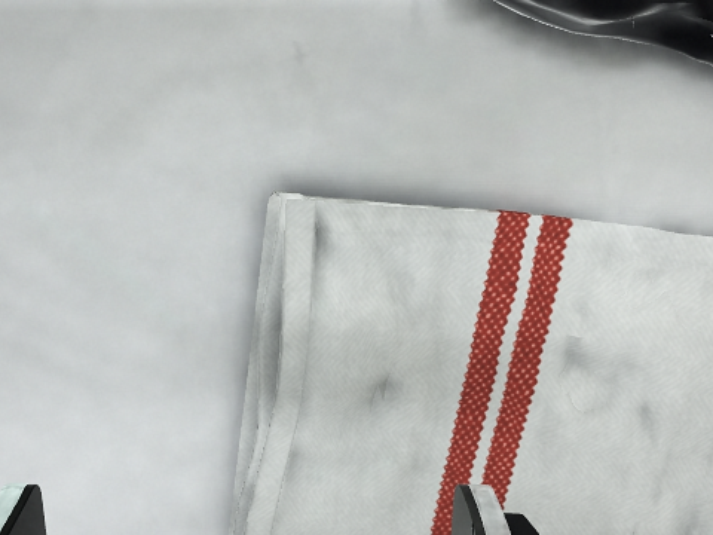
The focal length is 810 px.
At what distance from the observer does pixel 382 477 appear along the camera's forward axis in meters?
0.258

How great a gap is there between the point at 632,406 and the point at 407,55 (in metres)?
0.128

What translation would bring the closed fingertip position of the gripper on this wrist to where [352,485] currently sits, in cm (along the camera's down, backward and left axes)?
(2.0, -8.0, -2.1)

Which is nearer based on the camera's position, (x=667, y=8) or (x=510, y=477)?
(x=667, y=8)

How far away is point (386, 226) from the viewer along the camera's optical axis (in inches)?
9.08

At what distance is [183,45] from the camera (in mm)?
220

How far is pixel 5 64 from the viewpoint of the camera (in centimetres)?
22.0

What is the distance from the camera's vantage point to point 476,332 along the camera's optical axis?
246 mm

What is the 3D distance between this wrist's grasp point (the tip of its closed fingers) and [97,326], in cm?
9.4

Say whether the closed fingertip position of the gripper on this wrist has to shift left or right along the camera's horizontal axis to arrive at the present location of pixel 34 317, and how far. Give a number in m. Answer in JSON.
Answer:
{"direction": "left", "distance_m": 0.077}

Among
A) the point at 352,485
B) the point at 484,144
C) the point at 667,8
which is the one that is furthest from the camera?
the point at 352,485

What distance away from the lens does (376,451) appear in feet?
0.841

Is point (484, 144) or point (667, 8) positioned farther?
point (484, 144)

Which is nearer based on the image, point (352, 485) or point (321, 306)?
point (321, 306)

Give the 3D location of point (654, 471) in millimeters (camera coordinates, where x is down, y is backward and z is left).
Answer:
(65, -263, -94)

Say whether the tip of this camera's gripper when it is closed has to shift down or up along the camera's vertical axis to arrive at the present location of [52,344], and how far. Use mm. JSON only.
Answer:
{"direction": "up", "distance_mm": 25}

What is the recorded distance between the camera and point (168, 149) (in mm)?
230

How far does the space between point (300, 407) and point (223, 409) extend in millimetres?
29

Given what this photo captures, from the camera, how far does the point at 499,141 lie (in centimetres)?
23.3

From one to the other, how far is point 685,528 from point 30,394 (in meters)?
0.219

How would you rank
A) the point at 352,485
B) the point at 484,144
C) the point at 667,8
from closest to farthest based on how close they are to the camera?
the point at 667,8, the point at 484,144, the point at 352,485

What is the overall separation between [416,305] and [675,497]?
0.111 meters

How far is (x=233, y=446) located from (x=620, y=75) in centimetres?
16.2

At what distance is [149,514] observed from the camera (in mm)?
269

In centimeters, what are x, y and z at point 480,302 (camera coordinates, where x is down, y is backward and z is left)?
(1.0, -24.3, -3.7)

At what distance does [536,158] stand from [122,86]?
0.119 meters

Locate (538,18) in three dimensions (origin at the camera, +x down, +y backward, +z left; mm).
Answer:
(-65, -214, -47)
